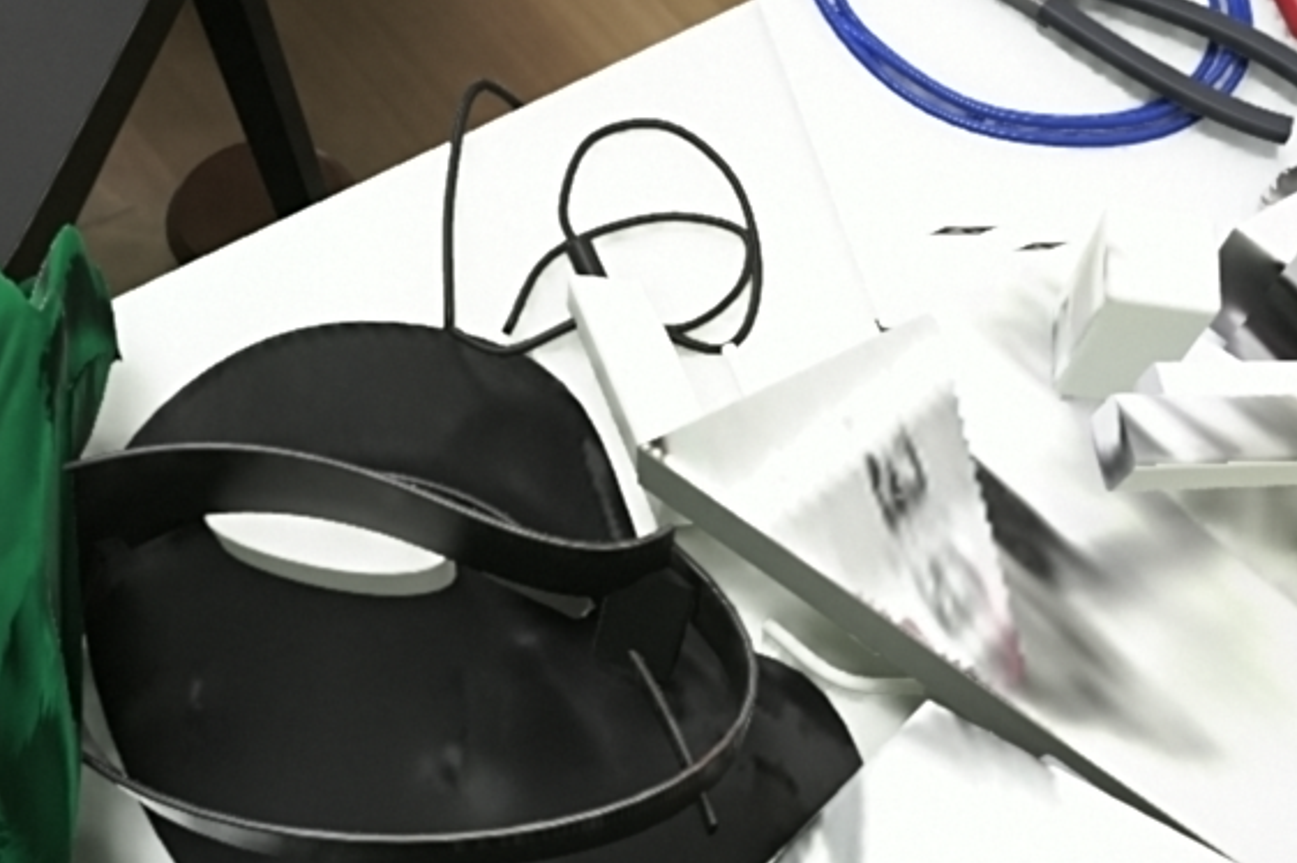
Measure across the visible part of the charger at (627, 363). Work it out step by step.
True size ≈ 3.2 cm
Opposite edges: (595, 377), (671, 346)
Apparent size = √((671 − 595)² + (377 − 346)²) = 82 px
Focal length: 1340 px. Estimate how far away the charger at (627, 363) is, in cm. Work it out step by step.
Depth = focal length × true size / apparent size = 1340 × 3.2 / 82 = 52.3 cm
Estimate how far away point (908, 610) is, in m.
0.42
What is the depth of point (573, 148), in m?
0.58
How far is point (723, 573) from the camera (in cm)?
50.7
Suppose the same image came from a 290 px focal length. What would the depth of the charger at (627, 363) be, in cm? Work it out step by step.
Depth = focal length × true size / apparent size = 290 × 3.2 / 82 = 11.3 cm
